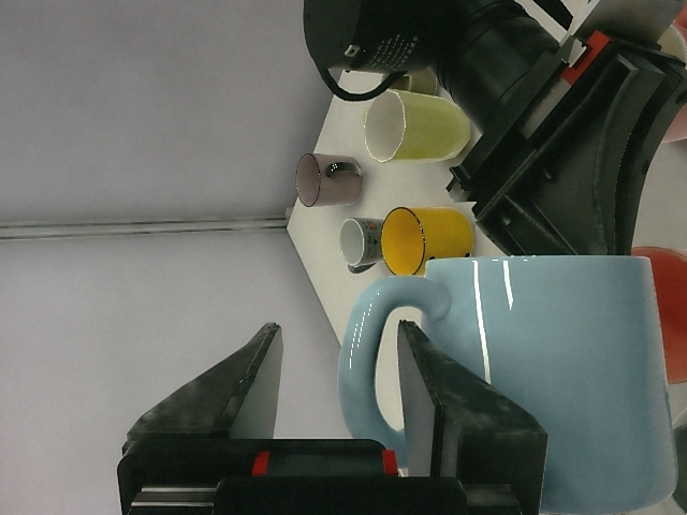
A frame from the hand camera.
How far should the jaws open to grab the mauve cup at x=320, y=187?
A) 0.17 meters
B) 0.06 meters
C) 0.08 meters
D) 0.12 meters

C

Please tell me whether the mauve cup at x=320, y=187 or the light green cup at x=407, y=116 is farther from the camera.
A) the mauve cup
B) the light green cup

A

